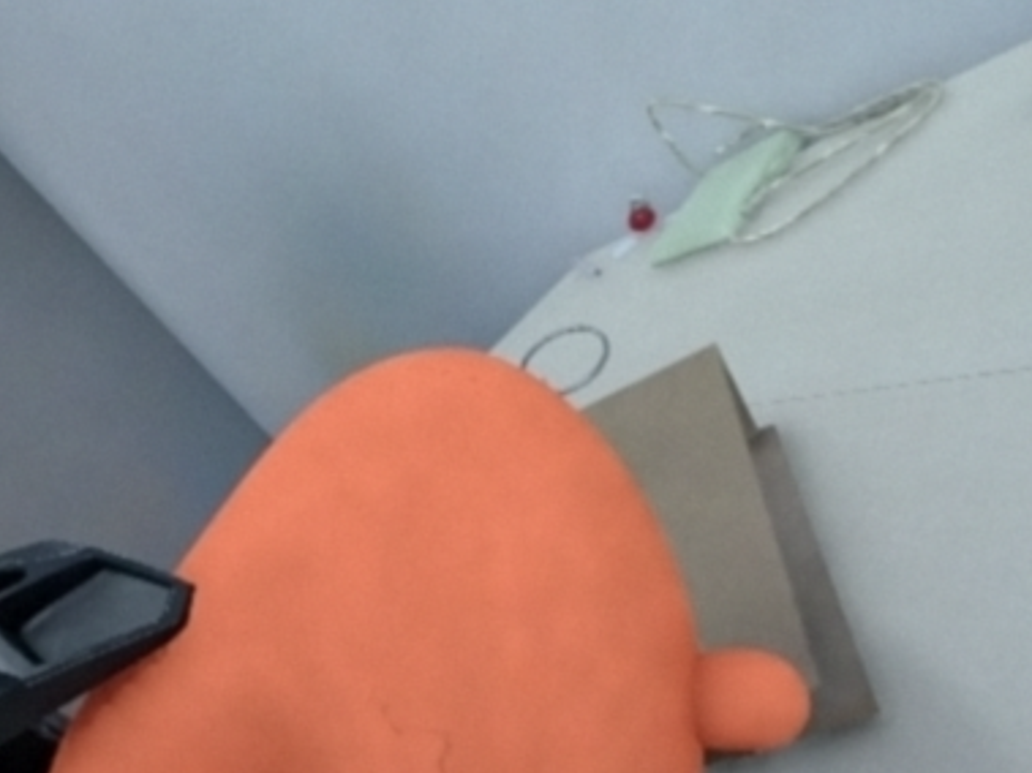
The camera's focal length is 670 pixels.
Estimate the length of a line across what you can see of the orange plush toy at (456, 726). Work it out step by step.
Physical span ≈ 9.2 cm
Edges: (70, 726), (803, 726)
Span in pixels = 803 - 70 = 733 px
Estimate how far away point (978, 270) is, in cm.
29.7
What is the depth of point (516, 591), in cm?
7.6
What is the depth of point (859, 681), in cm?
17.3
